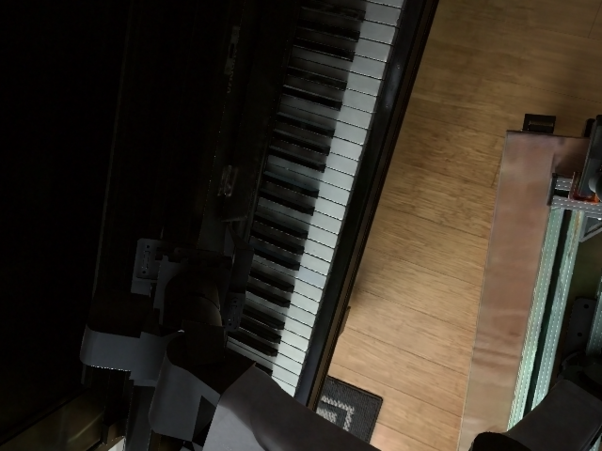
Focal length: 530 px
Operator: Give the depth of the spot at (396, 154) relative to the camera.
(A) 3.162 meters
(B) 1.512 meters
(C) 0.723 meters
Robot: B
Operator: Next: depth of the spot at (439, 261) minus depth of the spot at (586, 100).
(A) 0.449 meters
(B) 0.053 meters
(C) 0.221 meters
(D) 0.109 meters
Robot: C
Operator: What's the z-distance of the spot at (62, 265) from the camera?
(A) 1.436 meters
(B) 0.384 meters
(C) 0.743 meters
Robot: C
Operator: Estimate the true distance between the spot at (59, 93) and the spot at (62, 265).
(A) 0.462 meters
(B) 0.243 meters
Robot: B
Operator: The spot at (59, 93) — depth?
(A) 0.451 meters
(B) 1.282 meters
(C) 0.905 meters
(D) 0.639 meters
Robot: D
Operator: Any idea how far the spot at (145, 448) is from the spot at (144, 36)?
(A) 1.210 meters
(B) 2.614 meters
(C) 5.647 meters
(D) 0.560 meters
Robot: D
